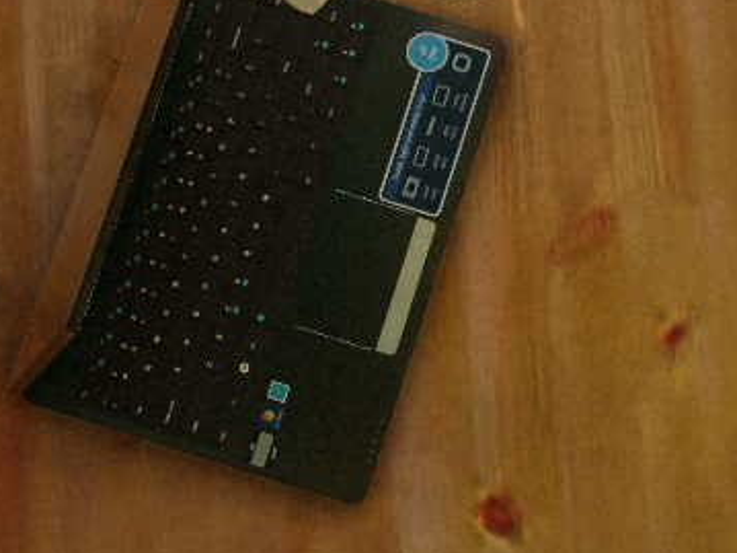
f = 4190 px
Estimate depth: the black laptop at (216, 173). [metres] The black laptop at (216, 173) sits about 2.4 m away.
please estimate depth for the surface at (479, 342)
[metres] Estimated at 2.4 m.
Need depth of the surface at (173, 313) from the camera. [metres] About 2.4 m.
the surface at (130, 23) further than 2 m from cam Yes.
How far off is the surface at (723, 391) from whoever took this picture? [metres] Estimated at 2.4 m.
